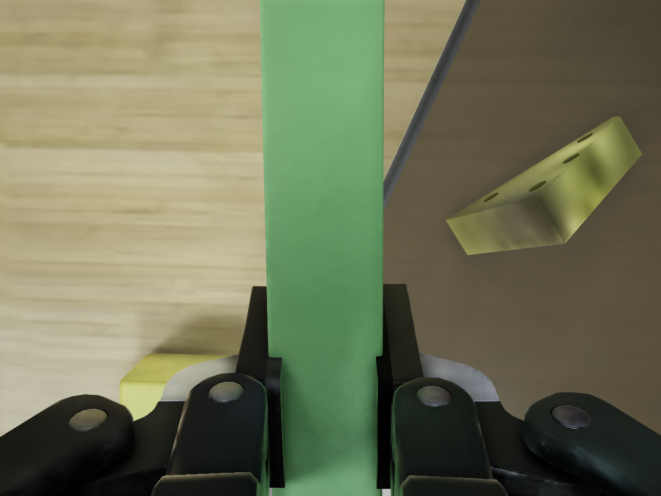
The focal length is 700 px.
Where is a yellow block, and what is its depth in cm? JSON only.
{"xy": [546, 186], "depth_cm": 25.9}
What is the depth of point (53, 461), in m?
0.089
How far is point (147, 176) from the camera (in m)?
0.343
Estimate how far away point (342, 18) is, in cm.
10.8
